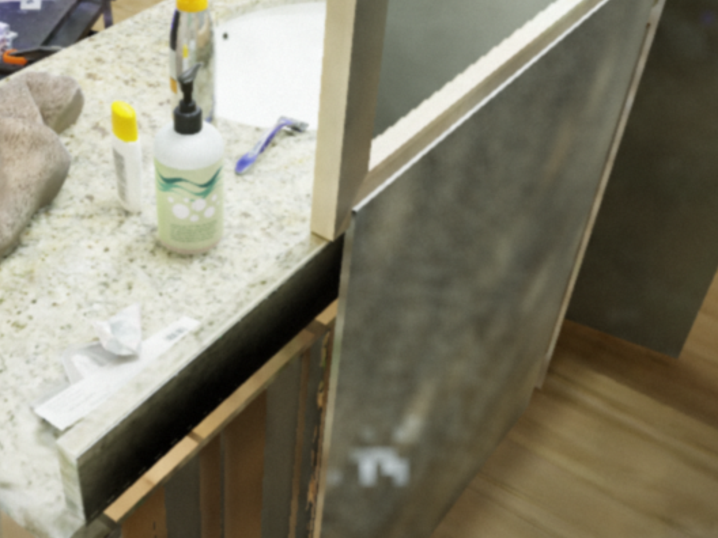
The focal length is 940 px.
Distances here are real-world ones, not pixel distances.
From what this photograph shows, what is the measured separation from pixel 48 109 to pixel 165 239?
23.8cm

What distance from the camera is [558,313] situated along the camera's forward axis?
1854mm

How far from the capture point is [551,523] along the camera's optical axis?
1745 mm

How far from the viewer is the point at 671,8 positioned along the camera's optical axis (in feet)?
5.541

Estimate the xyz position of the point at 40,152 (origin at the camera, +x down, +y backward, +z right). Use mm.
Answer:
(-117, -913, -320)

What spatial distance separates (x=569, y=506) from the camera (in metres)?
1.780

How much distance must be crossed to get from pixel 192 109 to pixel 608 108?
804 millimetres

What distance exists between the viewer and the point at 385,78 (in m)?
0.805

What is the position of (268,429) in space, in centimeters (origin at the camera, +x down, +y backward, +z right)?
(15.3, -89.1, -8.7)

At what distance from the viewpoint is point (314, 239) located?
83.0 cm

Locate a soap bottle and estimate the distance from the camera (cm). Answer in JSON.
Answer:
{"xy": [180, 175], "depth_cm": 85.4}

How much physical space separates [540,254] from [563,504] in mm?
548

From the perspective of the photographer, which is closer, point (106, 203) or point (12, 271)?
point (12, 271)

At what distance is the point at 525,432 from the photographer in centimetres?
190.5

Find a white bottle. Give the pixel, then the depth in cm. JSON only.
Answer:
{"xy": [132, 163], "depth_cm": 91.7}

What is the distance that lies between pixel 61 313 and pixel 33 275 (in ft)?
0.211

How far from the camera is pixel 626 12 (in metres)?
1.308
